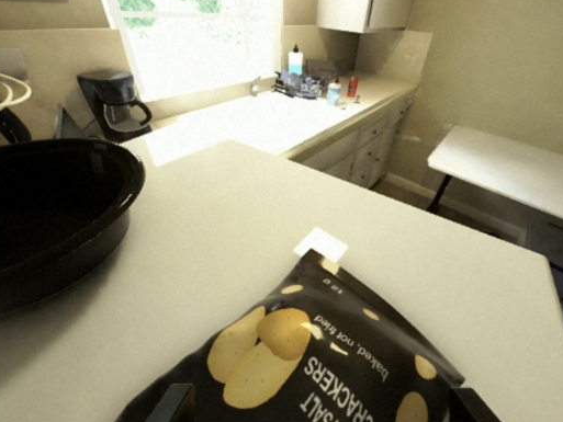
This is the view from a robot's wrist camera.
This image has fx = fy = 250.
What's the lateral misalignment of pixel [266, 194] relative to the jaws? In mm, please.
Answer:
Left 51 mm.
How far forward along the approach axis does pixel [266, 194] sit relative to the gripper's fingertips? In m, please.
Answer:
0.188 m.
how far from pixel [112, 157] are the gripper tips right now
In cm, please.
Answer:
26.2 cm.
